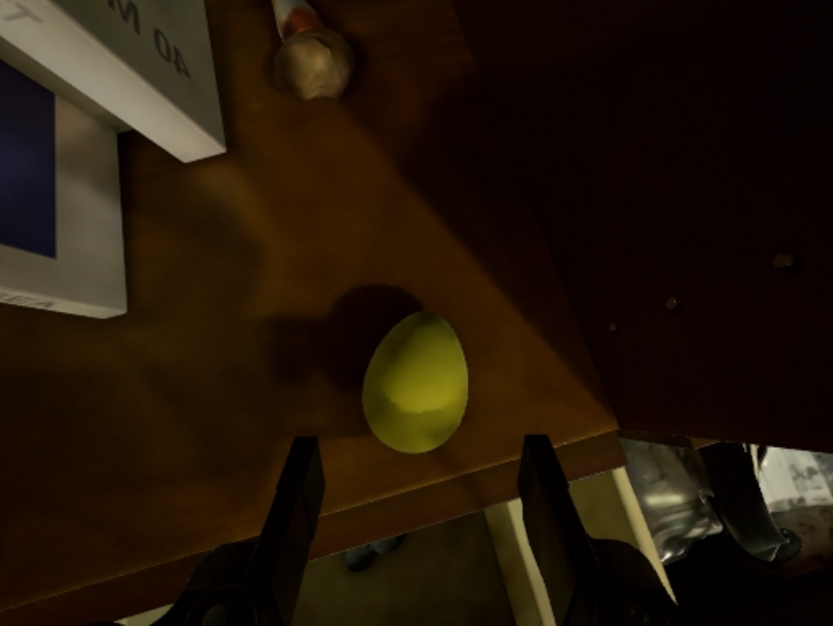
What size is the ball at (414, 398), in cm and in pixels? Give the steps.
True size ≈ 4.8 cm
Edges: (414, 312), (414, 453)
Apparent size = 453 − 312 = 141 px
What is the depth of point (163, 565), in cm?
14.3
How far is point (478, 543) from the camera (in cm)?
42.3
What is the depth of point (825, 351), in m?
0.069
